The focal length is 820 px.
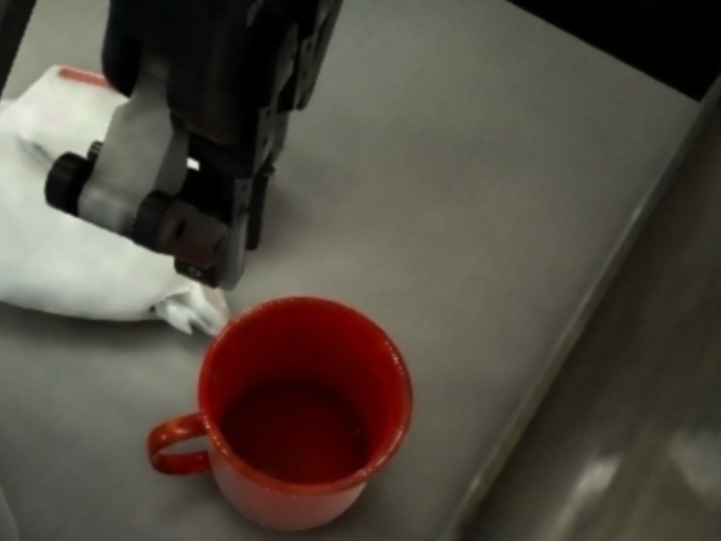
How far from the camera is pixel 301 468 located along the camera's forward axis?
1.320ft

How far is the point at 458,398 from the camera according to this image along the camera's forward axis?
44.0 centimetres

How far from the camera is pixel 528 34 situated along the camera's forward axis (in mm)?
600

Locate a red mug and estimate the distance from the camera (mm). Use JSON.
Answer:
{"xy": [265, 400], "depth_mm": 418}

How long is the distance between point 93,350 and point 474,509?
0.685 feet

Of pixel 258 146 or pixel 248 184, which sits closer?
pixel 258 146

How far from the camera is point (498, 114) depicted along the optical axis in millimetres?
555

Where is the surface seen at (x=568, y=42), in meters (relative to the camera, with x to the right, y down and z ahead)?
(0.145, -0.158, 0.602)

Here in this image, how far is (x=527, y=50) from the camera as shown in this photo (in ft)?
1.940

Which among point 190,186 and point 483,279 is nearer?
point 190,186

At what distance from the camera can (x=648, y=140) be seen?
56.3cm

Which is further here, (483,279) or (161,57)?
(483,279)

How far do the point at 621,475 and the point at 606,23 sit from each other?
1.269ft

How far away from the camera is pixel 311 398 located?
1.389ft

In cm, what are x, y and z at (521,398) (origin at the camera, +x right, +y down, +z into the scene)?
(8.7, 7.0, 44.6)

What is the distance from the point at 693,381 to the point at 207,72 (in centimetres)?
38.7

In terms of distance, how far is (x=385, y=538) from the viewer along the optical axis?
15.46 inches

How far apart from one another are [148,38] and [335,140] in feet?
1.217
